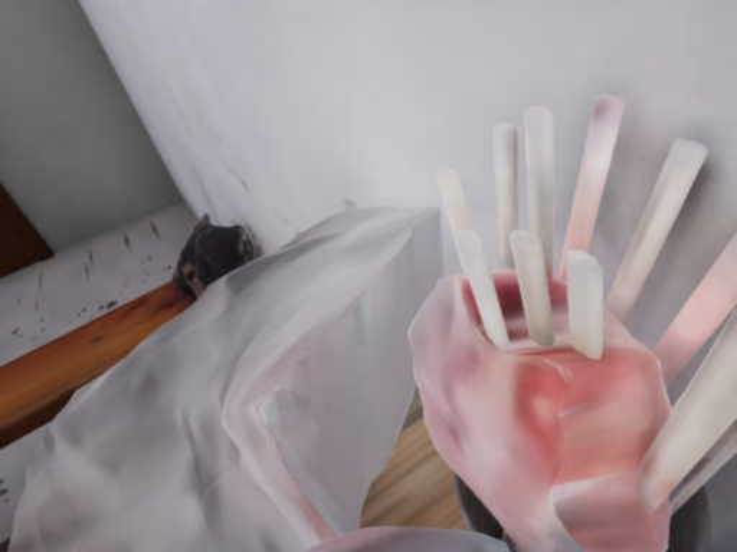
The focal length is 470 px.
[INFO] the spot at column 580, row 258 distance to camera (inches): 3.7
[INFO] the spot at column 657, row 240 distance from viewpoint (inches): 4.9
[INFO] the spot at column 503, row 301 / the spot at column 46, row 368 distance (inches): 38.4
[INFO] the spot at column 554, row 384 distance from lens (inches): 4.2
